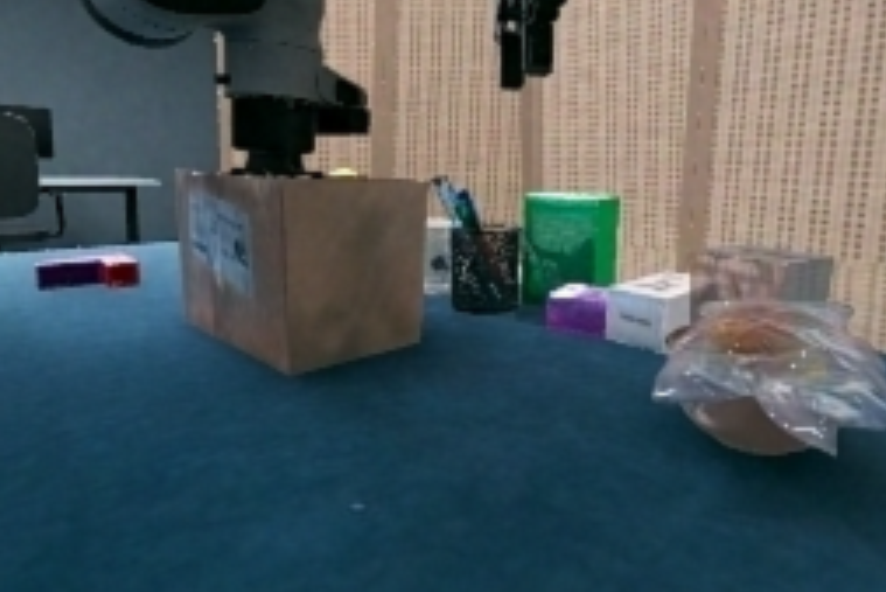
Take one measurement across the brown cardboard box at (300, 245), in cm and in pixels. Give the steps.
Actual size ≈ 15.4 cm
Edge pixels: (295, 374), (303, 175)
Apparent size = √((303 - 295)² + (374 - 175)²) = 199 px
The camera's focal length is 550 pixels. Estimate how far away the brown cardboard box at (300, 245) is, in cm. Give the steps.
Distance from the camera = focal length · actual size / apparent size = 550 · 15.4 / 199 = 42.6 cm
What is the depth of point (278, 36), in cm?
49.2
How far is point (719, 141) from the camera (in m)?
1.236
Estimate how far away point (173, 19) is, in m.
0.449
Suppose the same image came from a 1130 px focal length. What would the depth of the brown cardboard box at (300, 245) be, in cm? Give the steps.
Distance from the camera = focal length · actual size / apparent size = 1130 · 15.4 / 199 = 87.4 cm
